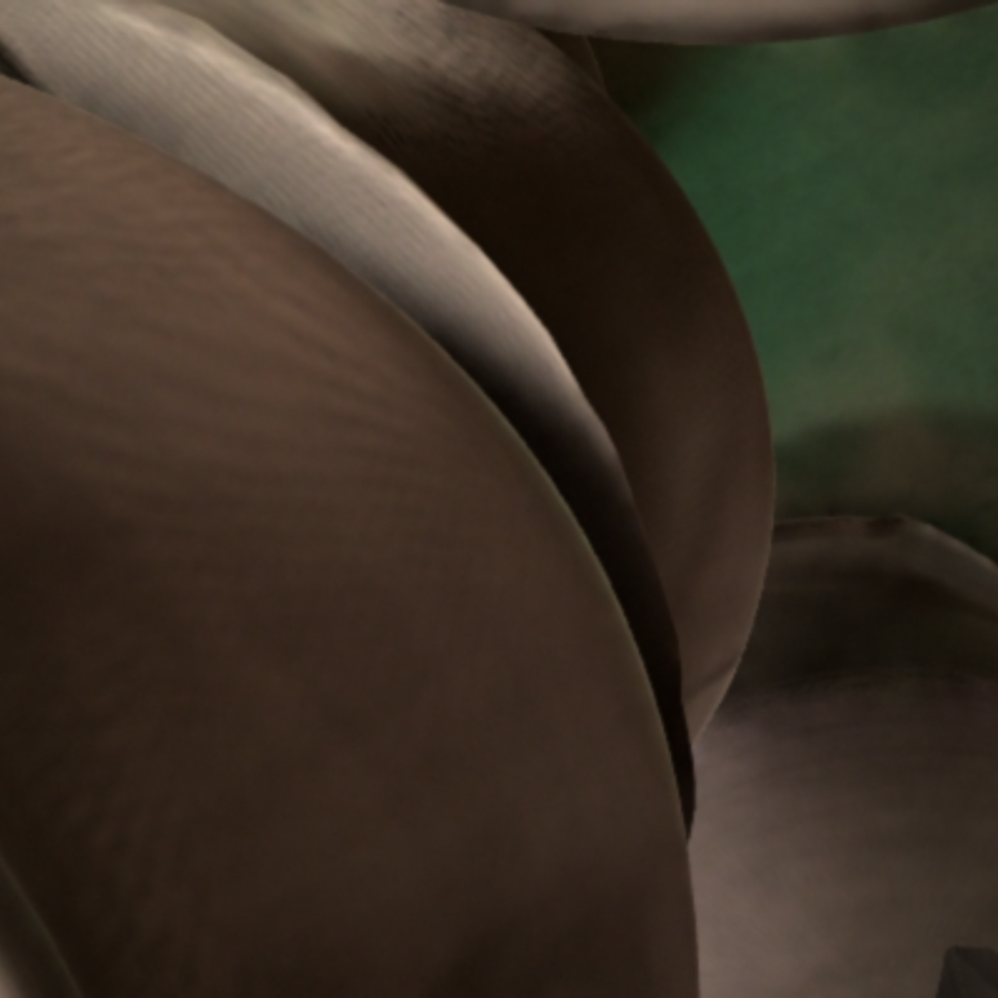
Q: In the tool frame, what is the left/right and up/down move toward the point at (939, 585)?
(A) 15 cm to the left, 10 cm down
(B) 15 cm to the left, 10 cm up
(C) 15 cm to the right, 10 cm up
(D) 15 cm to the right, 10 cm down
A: (D) 15 cm to the right, 10 cm down
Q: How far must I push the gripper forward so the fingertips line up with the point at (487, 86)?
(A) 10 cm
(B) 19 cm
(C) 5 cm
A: (A) 10 cm
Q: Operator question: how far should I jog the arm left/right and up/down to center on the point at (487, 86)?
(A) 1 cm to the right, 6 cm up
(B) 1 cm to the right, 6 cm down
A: (A) 1 cm to the right, 6 cm up
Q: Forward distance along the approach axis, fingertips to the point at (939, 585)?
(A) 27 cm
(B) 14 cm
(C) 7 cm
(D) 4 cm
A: (A) 27 cm
